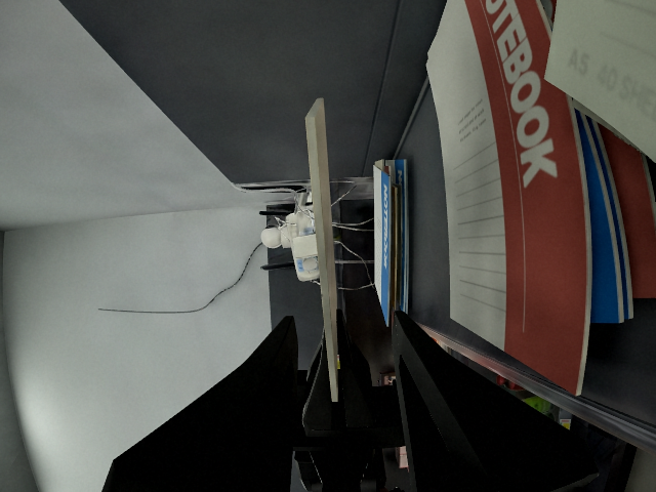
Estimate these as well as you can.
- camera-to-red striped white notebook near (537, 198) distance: 5.4 inches
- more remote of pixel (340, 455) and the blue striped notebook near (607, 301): Pixel (340, 455)
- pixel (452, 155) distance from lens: 9.8 inches
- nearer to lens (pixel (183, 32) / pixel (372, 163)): Pixel (183, 32)
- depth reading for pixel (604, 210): 3.7 inches
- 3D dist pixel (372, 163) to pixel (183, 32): 18.5 inches
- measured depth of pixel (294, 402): 3.9 inches
